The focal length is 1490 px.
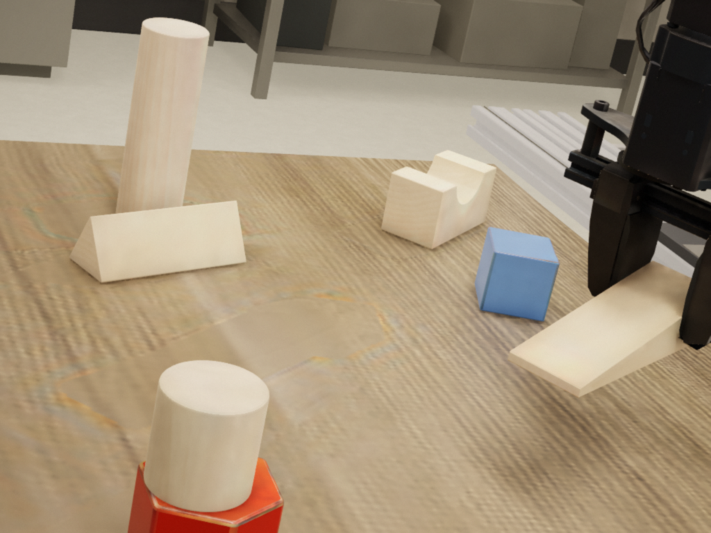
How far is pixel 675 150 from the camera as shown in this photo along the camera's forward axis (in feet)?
1.604

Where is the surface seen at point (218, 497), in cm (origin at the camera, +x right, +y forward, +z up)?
(-3.6, 38.9, -6.0)

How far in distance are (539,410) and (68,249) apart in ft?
0.689

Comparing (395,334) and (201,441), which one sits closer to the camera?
(201,441)

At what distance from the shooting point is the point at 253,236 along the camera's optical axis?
0.686 metres

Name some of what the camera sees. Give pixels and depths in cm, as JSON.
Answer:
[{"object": "wooden arch block", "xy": [465, 180], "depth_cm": 74.3}, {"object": "tall wooden cylinder", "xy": [173, 80], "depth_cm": 64.1}, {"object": "wooden triangular prism", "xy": [126, 259], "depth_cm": 61.5}, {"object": "blue wooden cube", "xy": [515, 256], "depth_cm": 64.6}]

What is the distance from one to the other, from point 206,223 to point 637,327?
0.685ft

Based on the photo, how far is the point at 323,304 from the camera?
63.1 cm

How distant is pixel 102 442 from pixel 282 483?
61mm

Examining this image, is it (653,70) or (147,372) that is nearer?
(653,70)

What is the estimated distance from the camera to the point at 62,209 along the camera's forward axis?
26.43 inches

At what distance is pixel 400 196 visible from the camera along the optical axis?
71.4 centimetres

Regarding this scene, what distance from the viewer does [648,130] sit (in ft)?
1.621

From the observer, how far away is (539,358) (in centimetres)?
49.7

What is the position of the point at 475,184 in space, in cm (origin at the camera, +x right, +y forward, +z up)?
(6.0, 74.0, 4.1)

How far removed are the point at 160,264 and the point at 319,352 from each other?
8.5 cm

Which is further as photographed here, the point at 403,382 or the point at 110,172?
the point at 110,172

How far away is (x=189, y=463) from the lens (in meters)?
0.384
